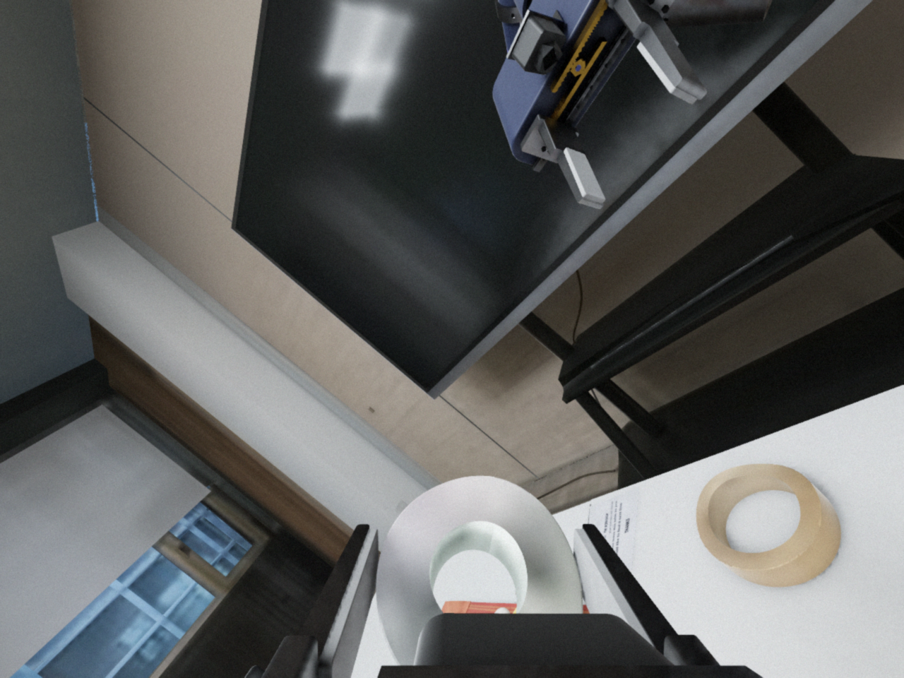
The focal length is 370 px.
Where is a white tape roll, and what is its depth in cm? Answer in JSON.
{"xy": [417, 535], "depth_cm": 12.7}
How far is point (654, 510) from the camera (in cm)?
42.9
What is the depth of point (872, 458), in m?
0.29
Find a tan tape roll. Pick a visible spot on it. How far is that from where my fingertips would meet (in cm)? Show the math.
Where the fingertips would meet: at (476, 552), depth: about 12.6 cm
Tan tape roll: at (824, 528), depth: about 27.1 cm
Ahead = object depth - fingertip depth = 27.1 - 12.6 = 14.5 cm
Right of the fingertips: about 26.8 cm
Down from the fingertips: about 6.7 cm
Distance = sqrt(ahead^2 + right^2 + down^2) = sqrt(14.5^2 + 26.8^2 + 6.7^2) = 31.2 cm
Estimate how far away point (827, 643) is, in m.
0.24
